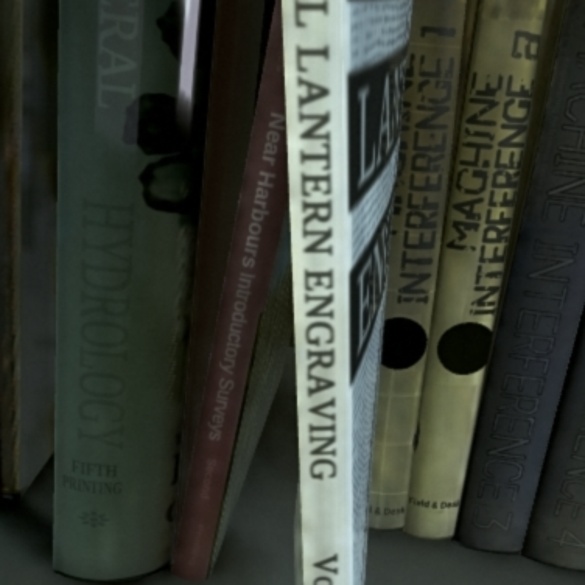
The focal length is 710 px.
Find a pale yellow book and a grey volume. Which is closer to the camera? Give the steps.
Pale yellow book: pixel (489, 83), depth ≈ 27.7 cm
Grey volume: pixel (577, 492), depth ≈ 33.2 cm
Depths: 27.7 < 33.2
Closer: pale yellow book
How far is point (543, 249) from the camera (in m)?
0.297
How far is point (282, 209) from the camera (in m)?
0.241
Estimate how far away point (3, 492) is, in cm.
30.9
